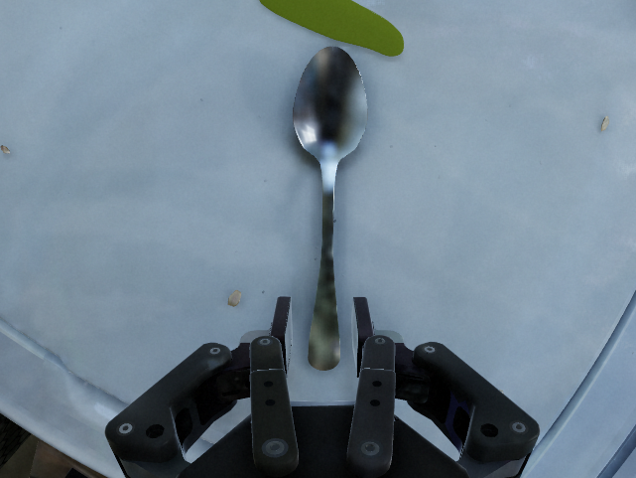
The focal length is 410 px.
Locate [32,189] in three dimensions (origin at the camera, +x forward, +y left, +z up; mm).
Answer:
(207, 171, 33)

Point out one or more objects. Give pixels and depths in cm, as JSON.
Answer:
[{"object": "silver metal spoon", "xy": [334, 89], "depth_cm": 18.9}]

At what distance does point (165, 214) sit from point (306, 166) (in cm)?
7.8

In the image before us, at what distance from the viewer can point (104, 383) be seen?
23.2cm

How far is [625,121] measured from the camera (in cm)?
20.3

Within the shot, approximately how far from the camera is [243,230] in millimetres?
211

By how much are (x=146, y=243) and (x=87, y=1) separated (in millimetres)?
149

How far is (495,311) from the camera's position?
8.74 inches

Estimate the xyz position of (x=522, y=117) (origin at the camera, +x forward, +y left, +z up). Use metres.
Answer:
(0.202, -0.111, 0.068)

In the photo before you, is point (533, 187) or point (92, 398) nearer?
point (533, 187)

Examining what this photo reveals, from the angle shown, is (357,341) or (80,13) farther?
(80,13)

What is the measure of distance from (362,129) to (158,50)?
116 millimetres

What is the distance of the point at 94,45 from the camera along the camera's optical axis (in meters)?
0.193

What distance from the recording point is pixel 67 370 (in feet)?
0.771

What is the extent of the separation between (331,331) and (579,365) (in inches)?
6.98

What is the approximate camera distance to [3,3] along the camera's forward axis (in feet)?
0.619

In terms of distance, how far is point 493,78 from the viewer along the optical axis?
19.8cm

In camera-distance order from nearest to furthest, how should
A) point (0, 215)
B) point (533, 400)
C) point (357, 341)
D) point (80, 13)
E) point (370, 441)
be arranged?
point (370, 441), point (357, 341), point (80, 13), point (0, 215), point (533, 400)
